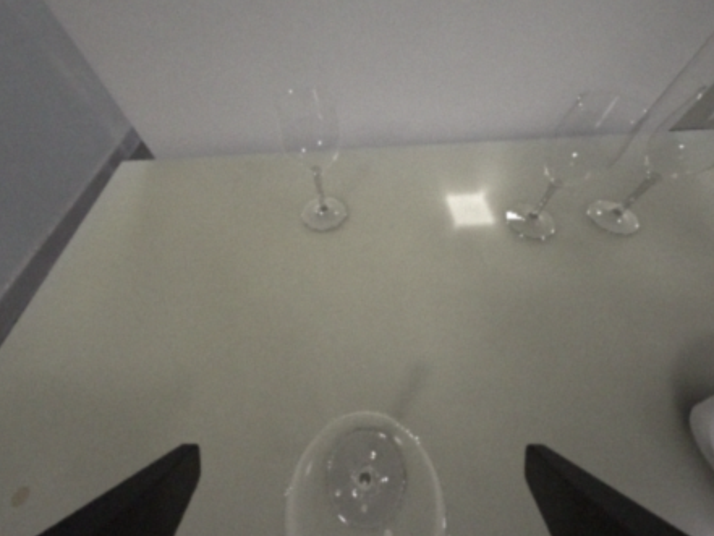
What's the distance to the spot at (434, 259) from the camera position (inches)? ~11.9 inches.
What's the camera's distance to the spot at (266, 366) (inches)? ~9.8 inches.
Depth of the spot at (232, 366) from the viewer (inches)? ~9.8 inches.
